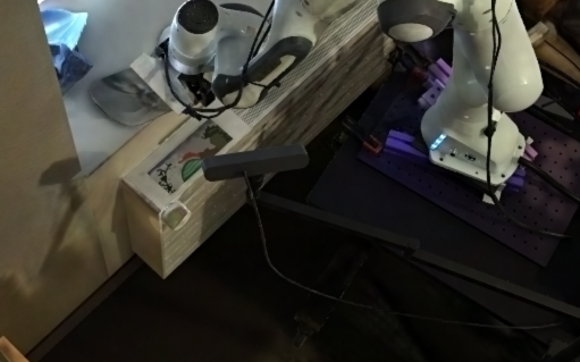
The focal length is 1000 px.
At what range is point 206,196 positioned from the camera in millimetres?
2390

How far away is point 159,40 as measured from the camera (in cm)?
216.7

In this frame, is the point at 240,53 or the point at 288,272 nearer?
the point at 240,53

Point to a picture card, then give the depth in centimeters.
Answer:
(177, 159), 224.9 centimeters

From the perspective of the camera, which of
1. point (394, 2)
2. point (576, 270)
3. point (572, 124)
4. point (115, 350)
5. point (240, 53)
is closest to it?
point (394, 2)

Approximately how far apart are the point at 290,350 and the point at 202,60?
112.0 cm

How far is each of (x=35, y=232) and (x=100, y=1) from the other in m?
0.530

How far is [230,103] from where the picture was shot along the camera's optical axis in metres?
1.749

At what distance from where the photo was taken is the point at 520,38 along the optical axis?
1.704 meters

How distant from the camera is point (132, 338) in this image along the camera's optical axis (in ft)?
8.841

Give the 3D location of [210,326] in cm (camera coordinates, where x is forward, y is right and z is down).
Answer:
(272.8, -21.8, 39.9)

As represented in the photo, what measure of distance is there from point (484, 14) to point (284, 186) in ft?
4.607

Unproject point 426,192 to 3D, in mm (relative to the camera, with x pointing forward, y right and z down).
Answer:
(2109, 288, 24)

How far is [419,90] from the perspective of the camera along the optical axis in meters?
2.209

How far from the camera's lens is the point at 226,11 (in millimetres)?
1771

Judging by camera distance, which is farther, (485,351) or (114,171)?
(485,351)

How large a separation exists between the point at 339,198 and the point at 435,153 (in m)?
0.219

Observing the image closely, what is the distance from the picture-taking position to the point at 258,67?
169.9cm
